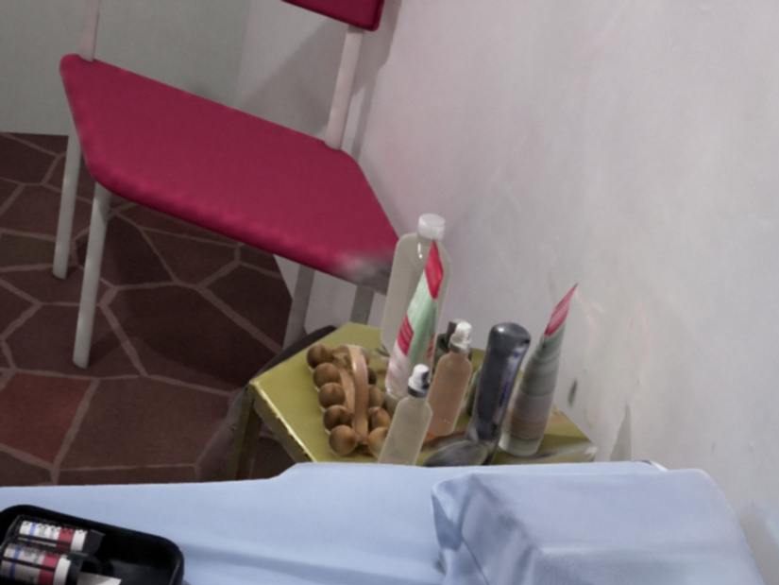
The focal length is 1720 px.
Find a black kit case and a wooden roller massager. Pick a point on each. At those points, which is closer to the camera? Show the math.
Black kit case: at (126, 559), depth: about 128.8 cm
Wooden roller massager: at (366, 414), depth: about 179.4 cm
Depths: 128.8 < 179.4
Answer: black kit case
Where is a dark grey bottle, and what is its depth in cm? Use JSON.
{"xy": [487, 409], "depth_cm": 177.7}
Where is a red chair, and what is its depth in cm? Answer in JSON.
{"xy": [228, 161], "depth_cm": 258.9}
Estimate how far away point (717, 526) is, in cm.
127.9
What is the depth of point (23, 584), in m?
1.23
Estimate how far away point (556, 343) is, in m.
1.78
